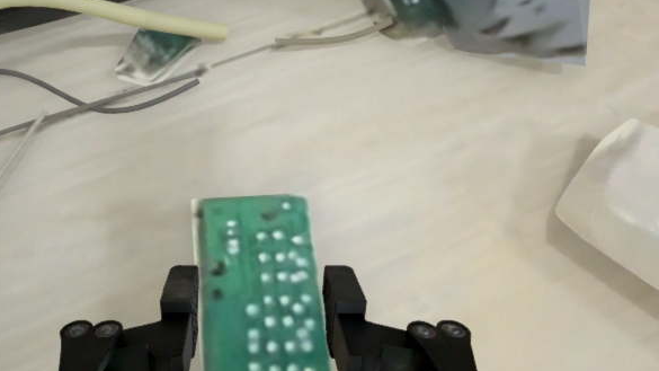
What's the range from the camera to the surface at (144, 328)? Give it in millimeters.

95 millimeters.

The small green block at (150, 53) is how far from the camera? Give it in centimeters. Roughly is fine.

Depth: 18 centimeters.

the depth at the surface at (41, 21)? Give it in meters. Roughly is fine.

0.17 meters, roughly.

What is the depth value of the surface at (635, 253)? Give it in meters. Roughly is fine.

It's 0.17 meters away.

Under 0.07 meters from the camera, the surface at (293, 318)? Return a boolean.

False

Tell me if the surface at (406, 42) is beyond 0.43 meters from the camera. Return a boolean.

False

